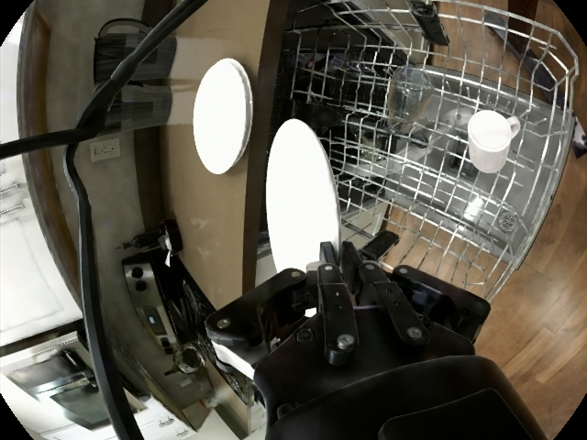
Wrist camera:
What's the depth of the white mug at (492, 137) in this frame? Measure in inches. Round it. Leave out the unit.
11
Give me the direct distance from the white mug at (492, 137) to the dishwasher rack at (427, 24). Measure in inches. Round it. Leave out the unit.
9
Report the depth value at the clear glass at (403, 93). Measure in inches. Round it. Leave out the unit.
12
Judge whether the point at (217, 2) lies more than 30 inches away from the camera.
Nope
